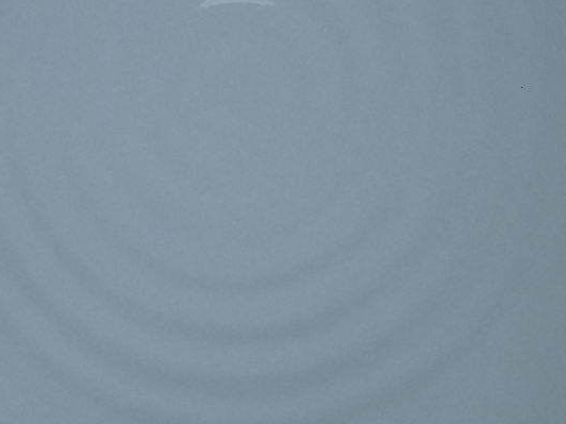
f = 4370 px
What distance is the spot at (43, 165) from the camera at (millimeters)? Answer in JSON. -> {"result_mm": 674}
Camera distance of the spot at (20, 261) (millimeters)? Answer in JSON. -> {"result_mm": 675}
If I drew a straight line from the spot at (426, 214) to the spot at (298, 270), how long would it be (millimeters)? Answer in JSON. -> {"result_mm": 22}
